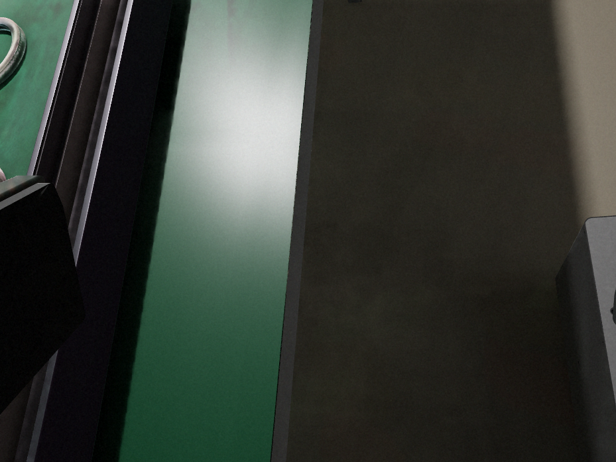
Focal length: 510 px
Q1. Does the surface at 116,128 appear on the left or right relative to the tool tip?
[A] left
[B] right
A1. [A]

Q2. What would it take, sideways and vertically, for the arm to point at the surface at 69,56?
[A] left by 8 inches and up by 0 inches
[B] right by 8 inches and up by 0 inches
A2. [A]

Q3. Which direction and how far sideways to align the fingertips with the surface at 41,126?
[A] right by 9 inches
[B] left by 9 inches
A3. [B]

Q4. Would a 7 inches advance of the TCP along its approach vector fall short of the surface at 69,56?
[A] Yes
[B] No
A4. [A]

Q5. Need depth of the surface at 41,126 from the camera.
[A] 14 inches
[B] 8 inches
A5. [A]

